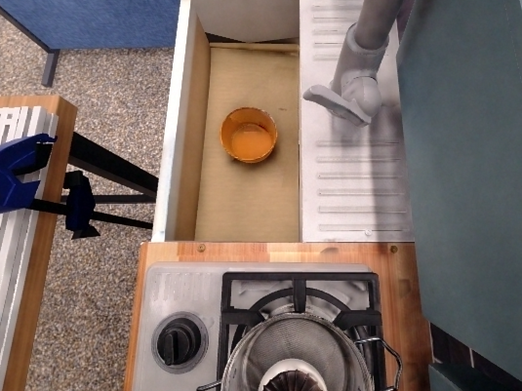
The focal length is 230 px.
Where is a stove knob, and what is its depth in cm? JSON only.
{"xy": [178, 346], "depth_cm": 18.8}
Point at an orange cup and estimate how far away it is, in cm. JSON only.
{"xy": [249, 138], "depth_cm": 35.0}
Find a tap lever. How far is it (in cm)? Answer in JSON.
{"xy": [356, 100], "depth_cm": 19.4}
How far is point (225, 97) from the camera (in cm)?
36.6
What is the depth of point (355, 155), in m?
0.244
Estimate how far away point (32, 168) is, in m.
0.228
